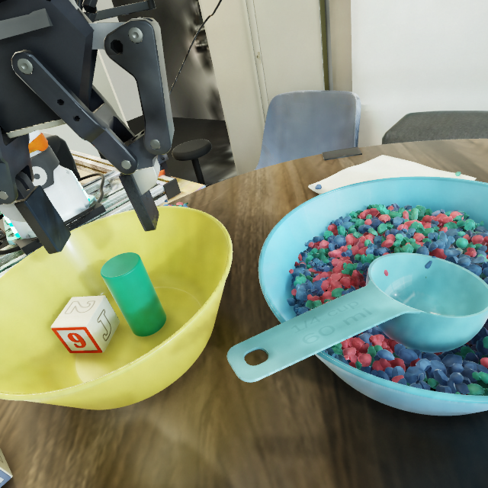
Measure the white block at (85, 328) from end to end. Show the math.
True size ≈ 4.1 cm
Endpoints: (85, 296), (85, 353)
Apparent size = 353 - 296 = 57 px
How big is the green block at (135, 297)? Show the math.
True size ≈ 6.4 cm
Endpoints: (115, 256), (154, 333)
Apparent size = √((154 - 115)² + (333 - 256)²) = 86 px
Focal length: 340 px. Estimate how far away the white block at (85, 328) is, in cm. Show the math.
Distance = focal length × true size / apparent size = 340 × 4.1 / 57 = 24.5 cm
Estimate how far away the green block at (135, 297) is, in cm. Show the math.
Distance = focal length × true size / apparent size = 340 × 6.4 / 86 = 25.3 cm
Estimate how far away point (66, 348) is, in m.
0.254
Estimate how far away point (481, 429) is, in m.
0.169
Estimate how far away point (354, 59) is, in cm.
166.0
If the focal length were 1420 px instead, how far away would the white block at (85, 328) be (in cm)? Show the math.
Distance = focal length × true size / apparent size = 1420 × 4.1 / 57 = 102.1 cm
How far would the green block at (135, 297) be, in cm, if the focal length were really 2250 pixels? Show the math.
Distance = focal length × true size / apparent size = 2250 × 6.4 / 86 = 167.4 cm
